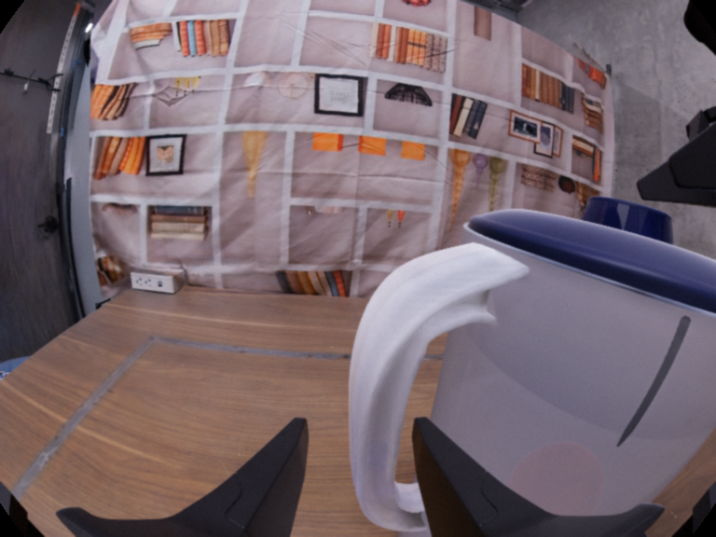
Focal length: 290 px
Q: Guess how far point (375,444) is from the lens. Reply in plain English.
A: From the viewpoint of this photo, point (375,444) is 9.8cm away.
Q: Tell me the distance from the camera to point (406,362). Reply in plain English.
A: Looking through the camera, point (406,362) is about 8.7cm away.
Q: Could you check if point (220,315) is closer to the camera than 80cm? True or false?
A: True.
Q: At what distance from the camera does point (550,191) appear? Reply in plain English.
A: As far as I can tell, point (550,191) is 71.3cm from the camera.
